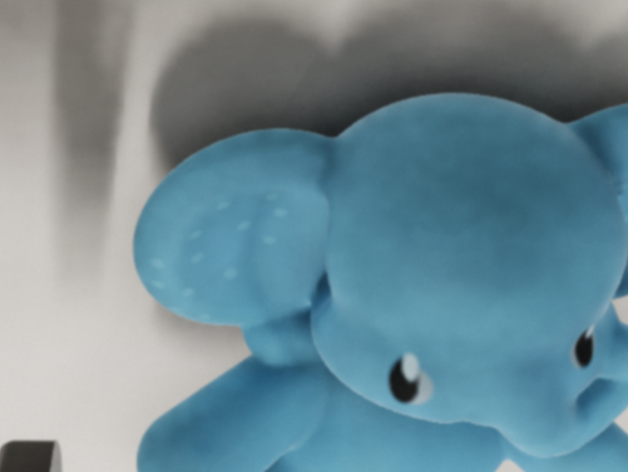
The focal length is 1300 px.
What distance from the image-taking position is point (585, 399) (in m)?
0.174

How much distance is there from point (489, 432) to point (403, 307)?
3.9cm

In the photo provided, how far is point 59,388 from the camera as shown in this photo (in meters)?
0.203

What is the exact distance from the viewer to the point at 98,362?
0.658 ft

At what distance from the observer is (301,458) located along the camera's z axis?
0.182 meters

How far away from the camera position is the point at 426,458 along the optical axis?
0.179 meters

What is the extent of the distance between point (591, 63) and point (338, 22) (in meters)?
0.034

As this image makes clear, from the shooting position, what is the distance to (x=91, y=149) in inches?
6.94

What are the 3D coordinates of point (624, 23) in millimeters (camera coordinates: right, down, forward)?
(39, -27, 172)

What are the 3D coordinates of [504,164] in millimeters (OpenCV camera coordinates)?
(22, -8, 153)

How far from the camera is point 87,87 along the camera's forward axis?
170 mm

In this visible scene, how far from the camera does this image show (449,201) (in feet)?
0.493

